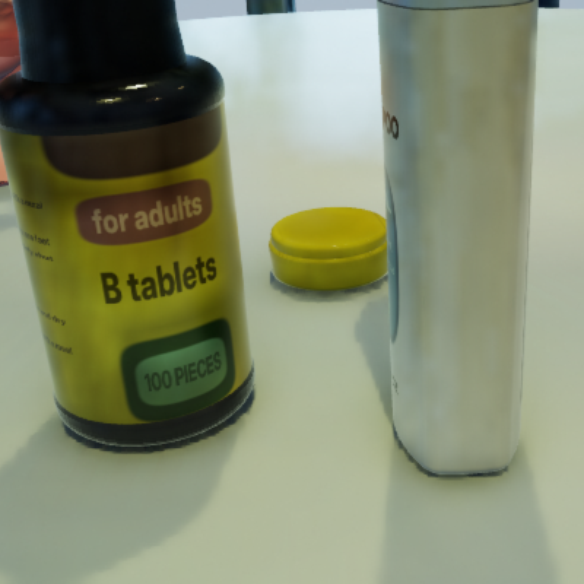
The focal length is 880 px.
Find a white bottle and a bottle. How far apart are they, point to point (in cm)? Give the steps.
White bottle: pixel (473, 291), depth ≈ 16.8 cm
Bottle: pixel (170, 297), depth ≈ 18.9 cm
Offset in the image plane ≈ 6.2 cm
Depth offset = 18.9 − 16.8 = 2.1 cm
Distance = √(offset in the image plane² + depth offset²) = √(6.2² + 2.1²) = 6.5 cm
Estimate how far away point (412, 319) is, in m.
0.177
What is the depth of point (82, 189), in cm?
17.6
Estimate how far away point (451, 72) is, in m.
0.151
